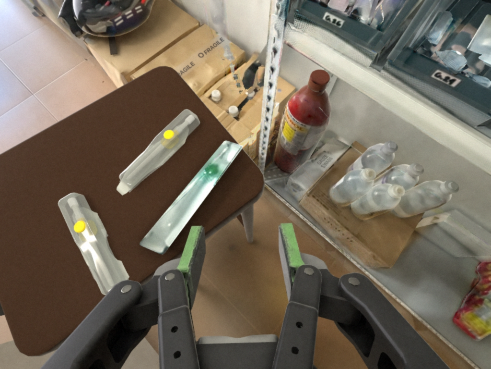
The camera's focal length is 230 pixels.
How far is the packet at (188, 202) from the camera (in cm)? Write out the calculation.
True span ≈ 14.1 cm
Endpoints: (150, 249), (238, 144)
Span in pixels = √((238 - 150)² + (249 - 144)²) = 137 px
Depth = focal length · true span / span in pixels = 230 · 14.1 / 137 = 23.7 cm
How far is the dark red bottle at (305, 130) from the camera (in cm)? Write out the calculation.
True span ≈ 13.4 cm
Endpoints: (280, 124), (322, 134)
Span in pixels = √((322 - 280)² + (134 - 124)²) = 43 px
Depth = focal length · true span / span in pixels = 230 · 13.4 / 43 = 71.7 cm
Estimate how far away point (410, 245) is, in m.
0.87
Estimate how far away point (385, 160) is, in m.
0.64
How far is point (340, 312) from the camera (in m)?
0.10
